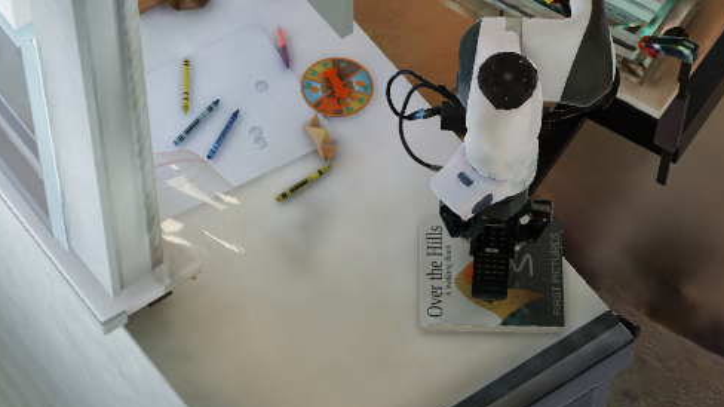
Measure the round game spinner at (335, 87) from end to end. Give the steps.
True size ≈ 9.8 cm
Edges: (299, 87), (373, 87)
Apparent size = 373 - 299 = 74 px
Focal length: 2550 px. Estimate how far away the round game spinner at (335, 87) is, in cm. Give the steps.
Depth = focal length × true size / apparent size = 2550 × 9.8 / 74 = 337.7 cm
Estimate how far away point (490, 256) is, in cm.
318.9
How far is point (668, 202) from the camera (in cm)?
461.4
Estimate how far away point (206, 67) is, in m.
3.399
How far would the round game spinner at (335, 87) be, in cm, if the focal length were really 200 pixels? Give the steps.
Depth = focal length × true size / apparent size = 200 × 9.8 / 74 = 26.5 cm
